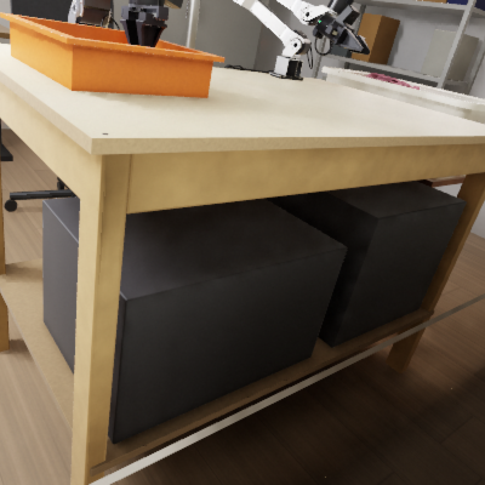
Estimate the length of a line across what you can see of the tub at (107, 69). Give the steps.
True size ≈ 39.4 cm
Opposite edges: (11, 47), (210, 77)
Apparent size = √((210 - 11)² + (77 - 47)²) = 201 px
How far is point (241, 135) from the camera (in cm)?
62.3
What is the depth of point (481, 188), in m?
1.265
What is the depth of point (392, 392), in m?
1.474
